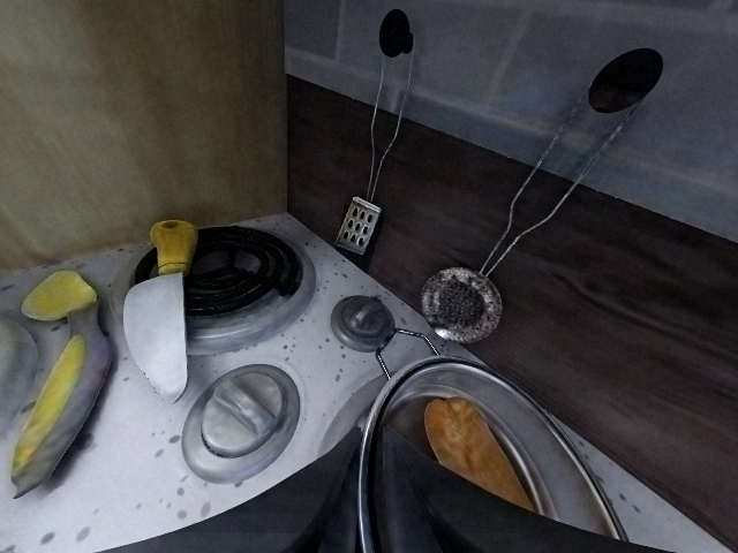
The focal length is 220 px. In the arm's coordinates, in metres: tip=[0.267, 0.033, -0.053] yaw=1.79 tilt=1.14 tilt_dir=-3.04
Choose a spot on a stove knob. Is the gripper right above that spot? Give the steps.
Stove knob: pixel (236, 400)
Where the gripper would land: (359, 446)
Error right in the image ~ -0.060 m
Error up in the image ~ 0.014 m
Image right, in the arm's axes = (cos(yaw), sin(yaw)) = (cos(1.79), sin(1.79)) = (-0.217, 0.976)
Image up, in the arm's axes = (-sin(yaw), cos(yaw)) = (-0.976, -0.217)
Move = error right * image right + error up * image up = -0.060 * (-0.217, 0.976) + 0.014 * (-0.976, -0.217) = (-0.001, -0.062) m
New position = tip + move = (0.267, 0.033) + (-0.001, -0.062) = (0.266, -0.029) m
Distance to move = sqrt((-0.001)**2 + (-0.062)**2) = 0.062 m
Lined up (within 0.02 m)? 0.062 >= 0.02, so no
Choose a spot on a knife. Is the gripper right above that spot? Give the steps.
Knife: pixel (156, 304)
Where the gripper would land: (359, 446)
Error right in the image ~ -0.122 m
Error up in the image ~ 0.060 m
Image right, in the arm's axes = (cos(yaw), sin(yaw)) = (cos(1.79), sin(1.79)) = (-0.217, 0.976)
Image up, in the arm's axes = (-sin(yaw), cos(yaw)) = (-0.976, -0.217)
Move = error right * image right + error up * image up = -0.122 * (-0.217, 0.976) + 0.060 * (-0.976, -0.217) = (-0.032, -0.132) m
New position = tip + move = (0.267, 0.033) + (-0.032, -0.132) = (0.235, -0.099) m
Distance to move = sqrt((-0.032)**2 + (-0.132)**2) = 0.136 m
Lined up (within 0.02 m)? 0.136 >= 0.02, so no
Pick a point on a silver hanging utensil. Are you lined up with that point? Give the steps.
Silver hanging utensil: pixel (363, 204)
Where the gripper would land: (359, 446)
Error right in the image ~ -0.013 m
Error up in the image ~ 0.148 m
Image right, in the arm's axes = (cos(yaw), sin(yaw)) = (cos(1.79), sin(1.79)) = (-0.217, 0.976)
Image up, in the arm's axes = (-sin(yaw), cos(yaw)) = (-0.976, -0.217)
Move = error right * image right + error up * image up = -0.013 * (-0.217, 0.976) + 0.148 * (-0.976, -0.217) = (-0.142, -0.045) m
New position = tip + move = (0.267, 0.033) + (-0.142, -0.045) = (0.125, -0.012) m
Distance to move = sqrt((-0.142)**2 + (-0.045)**2) = 0.149 m
Lined up (within 0.02 m)? 0.149 >= 0.02, so no
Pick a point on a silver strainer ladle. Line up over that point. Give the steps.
Silver strainer ladle: pixel (471, 330)
Where the gripper would land: (359, 446)
Error right in the image ~ 0.073 m
Error up in the image ~ 0.065 m
Image right, in the arm's axes = (cos(yaw), sin(yaw)) = (cos(1.79), sin(1.79)) = (-0.217, 0.976)
Image up, in the arm's axes = (-sin(yaw), cos(yaw)) = (-0.976, -0.217)
Move = error right * image right + error up * image up = 0.073 * (-0.217, 0.976) + 0.065 * (-0.976, -0.217) = (-0.079, 0.057) m
New position = tip + move = (0.267, 0.033) + (-0.079, 0.057) = (0.188, 0.090) m
Distance to move = sqrt((-0.079)**2 + 0.057**2) = 0.097 m
Lined up to begin with (within 0.02 m)? 0.097 >= 0.02, so no
